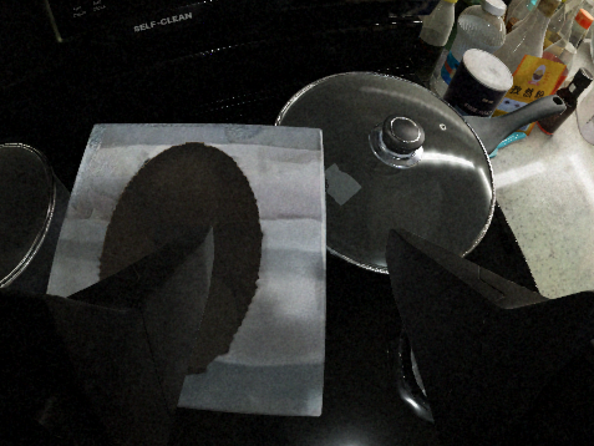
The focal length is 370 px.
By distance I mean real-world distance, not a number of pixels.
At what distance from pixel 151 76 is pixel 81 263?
14.39 inches

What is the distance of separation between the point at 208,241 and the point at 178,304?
0.03 metres

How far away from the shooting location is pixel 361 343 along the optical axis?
14.91 inches

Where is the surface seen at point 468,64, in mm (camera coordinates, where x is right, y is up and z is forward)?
(255, 225, 457)

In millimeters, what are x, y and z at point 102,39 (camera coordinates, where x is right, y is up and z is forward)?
(-207, 199, 319)

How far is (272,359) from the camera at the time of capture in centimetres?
12.1

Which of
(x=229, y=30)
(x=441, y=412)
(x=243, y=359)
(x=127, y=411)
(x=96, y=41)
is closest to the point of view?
(x=127, y=411)

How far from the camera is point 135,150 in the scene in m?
0.15

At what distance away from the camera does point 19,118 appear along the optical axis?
0.37m

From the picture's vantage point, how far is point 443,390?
0.246 feet

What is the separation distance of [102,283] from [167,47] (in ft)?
1.29

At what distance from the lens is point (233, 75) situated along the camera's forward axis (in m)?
0.47

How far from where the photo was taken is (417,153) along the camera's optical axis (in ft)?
1.18

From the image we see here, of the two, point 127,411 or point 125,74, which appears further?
point 125,74

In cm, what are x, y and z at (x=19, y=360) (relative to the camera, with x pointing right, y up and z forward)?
(-3.7, -2.0, 3.7)

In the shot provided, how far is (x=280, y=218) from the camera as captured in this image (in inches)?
5.57

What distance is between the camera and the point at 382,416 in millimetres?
346

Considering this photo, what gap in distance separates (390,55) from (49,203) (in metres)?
0.52

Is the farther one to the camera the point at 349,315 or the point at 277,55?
the point at 277,55

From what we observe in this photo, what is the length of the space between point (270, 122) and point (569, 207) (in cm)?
54.5

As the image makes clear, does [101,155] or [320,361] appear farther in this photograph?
[101,155]

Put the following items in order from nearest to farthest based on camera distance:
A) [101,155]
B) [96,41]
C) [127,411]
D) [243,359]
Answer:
[127,411], [243,359], [101,155], [96,41]

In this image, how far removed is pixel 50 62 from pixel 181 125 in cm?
29.8
